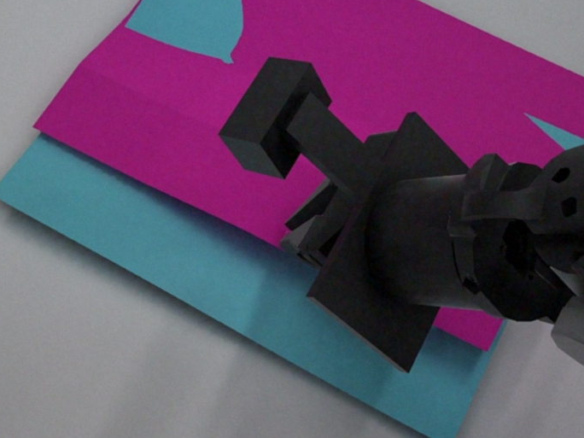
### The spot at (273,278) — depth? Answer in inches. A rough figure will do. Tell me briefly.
Roughly 18 inches from the viewpoint.

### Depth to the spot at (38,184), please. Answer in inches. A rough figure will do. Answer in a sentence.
That's 18 inches.

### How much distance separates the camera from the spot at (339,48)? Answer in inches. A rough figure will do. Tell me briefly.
Close to 20 inches.

